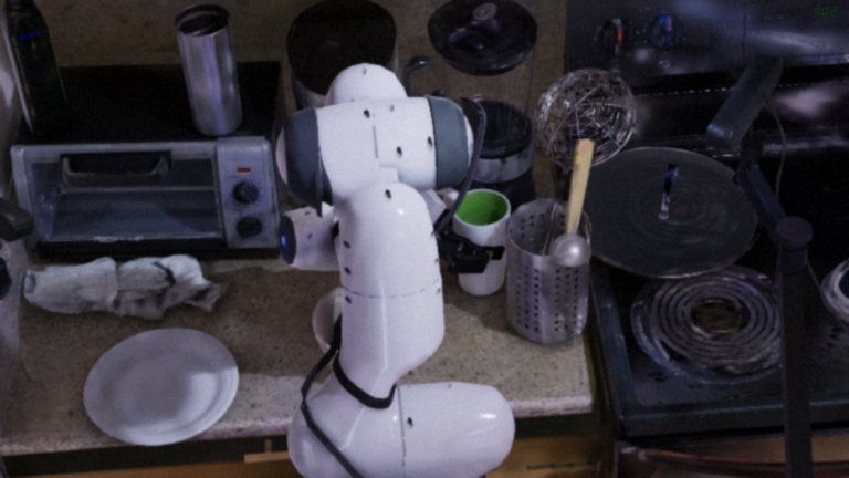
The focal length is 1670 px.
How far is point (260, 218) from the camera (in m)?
2.51
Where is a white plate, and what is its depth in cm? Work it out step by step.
Position in the image: (129, 397)
Edges: (84, 402), (237, 371)
Size in the image = √((237 − 84)² + (402 − 371)²) = 156 px
Real size ≈ 21.9 cm
Distance = focal length × real size ÷ size in the image = 1670 × 21.9 ÷ 156 = 234.4 cm
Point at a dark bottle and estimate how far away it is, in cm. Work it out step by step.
Position in the image: (45, 105)
Edges: (13, 72), (56, 61)
Size in the image = √((56 − 13)² + (72 − 61)²) = 44 px
Real size ≈ 6.8 cm
Distance = focal length × real size ÷ size in the image = 1670 × 6.8 ÷ 44 = 258.1 cm
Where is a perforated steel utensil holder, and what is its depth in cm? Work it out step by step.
Position in the image: (546, 334)
Edges: (547, 199), (547, 344)
Size in the image = 344 − 199 = 145 px
Real size ≈ 21.1 cm
Distance = focal length × real size ÷ size in the image = 1670 × 21.1 ÷ 145 = 243.0 cm
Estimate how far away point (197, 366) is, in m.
2.41
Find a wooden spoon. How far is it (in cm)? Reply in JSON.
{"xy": [585, 147], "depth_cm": 231.3}
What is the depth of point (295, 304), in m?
2.50
